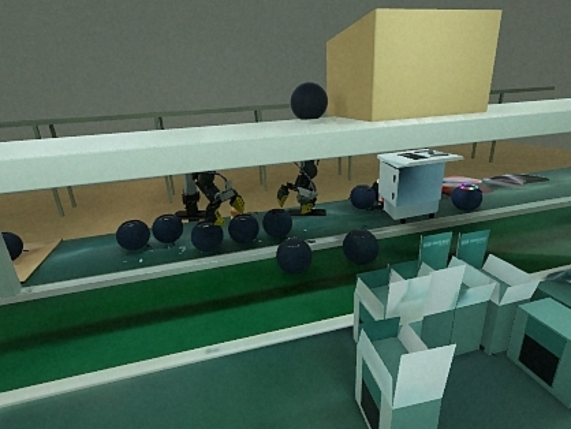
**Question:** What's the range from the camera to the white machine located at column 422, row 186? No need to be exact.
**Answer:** 129 centimeters.

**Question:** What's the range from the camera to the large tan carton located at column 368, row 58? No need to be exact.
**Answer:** 71 centimeters.

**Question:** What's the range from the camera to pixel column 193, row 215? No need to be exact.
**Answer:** 155 centimeters.

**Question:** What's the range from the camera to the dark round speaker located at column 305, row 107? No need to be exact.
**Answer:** 90 centimeters.

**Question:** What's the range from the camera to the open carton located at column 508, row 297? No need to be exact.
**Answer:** 63 centimeters.

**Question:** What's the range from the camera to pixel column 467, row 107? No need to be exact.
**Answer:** 80 centimeters.

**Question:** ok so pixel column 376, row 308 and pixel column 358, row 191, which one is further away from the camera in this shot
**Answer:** Pixel column 358, row 191.

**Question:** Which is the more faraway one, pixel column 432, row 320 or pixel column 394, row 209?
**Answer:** Pixel column 394, row 209.

